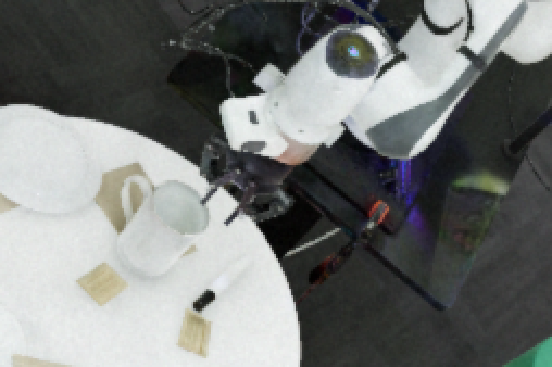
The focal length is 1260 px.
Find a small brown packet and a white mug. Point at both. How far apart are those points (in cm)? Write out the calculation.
Small brown packet: pixel (114, 283), depth: about 175.9 cm
White mug: pixel (166, 239), depth: about 172.0 cm
Gap in the image plane: about 10.0 cm
Depth gap = 175.9 - 172.0 = 3.9 cm
Total distance = sqrt(gap in the image plane^2 + depth gap^2) = sqrt(10.0^2 + 3.9^2) = 10.7 cm
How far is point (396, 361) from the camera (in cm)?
300.7
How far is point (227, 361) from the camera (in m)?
1.80
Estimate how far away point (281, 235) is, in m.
2.22
